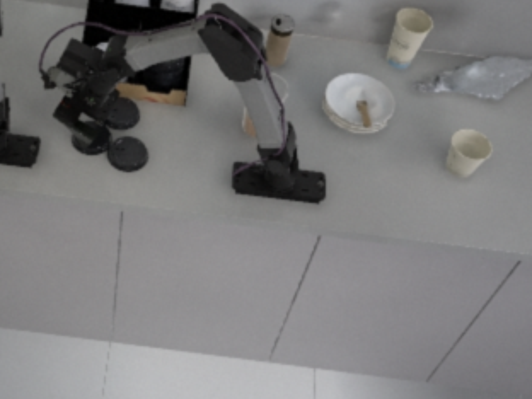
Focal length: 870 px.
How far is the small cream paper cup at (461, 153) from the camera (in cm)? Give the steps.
Real span: about 10.8 cm
Endpoints: (446, 169), (482, 133)
Span in pixels = sqrt((482 - 446)^2 + (169 - 133)^2) = 51 px
Distance from the camera = focal length * real span / span in pixels = 870 * 10.8 / 51 = 184.2 cm
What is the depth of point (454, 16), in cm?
207.2
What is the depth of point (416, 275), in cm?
207.6
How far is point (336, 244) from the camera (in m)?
2.012
